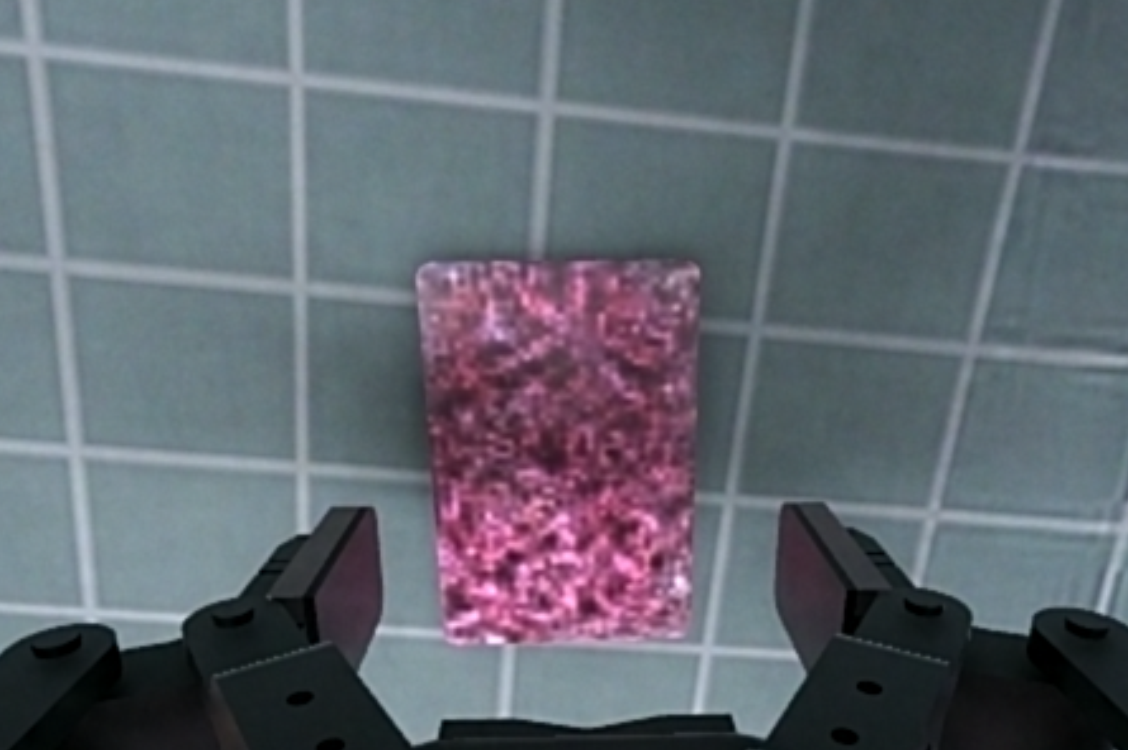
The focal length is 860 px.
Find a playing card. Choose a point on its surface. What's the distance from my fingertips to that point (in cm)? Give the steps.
Where the fingertips would meet: pixel (580, 551), depth ≈ 15.6 cm
Playing card: pixel (612, 421), depth ≈ 18.2 cm
Forward = object depth - fingertip depth = 18.2 - 15.6 = 2.6 cm
Right of the fingertips ≈ 0.6 cm
Down from the fingertips ≈ -2.5 cm
Total distance = √(forward² + right² + down²) = √(2.6² + 0.6² + (-2.5)²) = 3.7 cm
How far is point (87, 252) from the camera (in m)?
0.169
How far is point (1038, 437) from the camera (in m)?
0.191
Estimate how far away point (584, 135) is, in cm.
16.6
